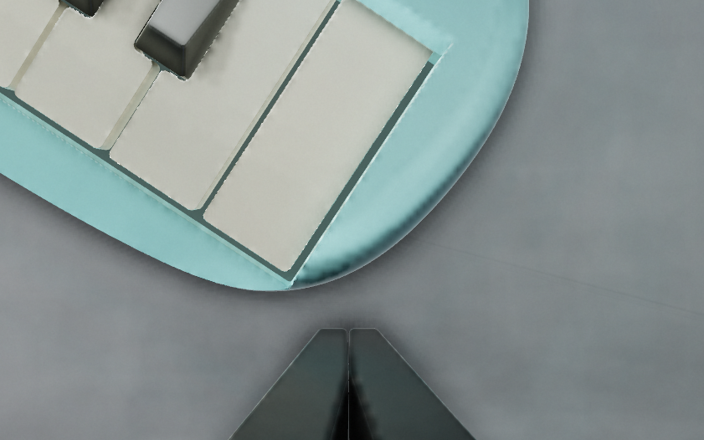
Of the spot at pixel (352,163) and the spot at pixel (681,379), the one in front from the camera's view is the spot at pixel (352,163).
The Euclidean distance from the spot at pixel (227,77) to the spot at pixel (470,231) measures five centimetres.
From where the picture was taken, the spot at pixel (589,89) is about thirteen centimetres away.
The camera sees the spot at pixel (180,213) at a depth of eleven centimetres.
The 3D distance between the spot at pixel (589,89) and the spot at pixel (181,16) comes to seven centimetres.
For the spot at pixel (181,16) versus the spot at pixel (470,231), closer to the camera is the spot at pixel (181,16).
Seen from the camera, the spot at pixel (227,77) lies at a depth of ten centimetres.
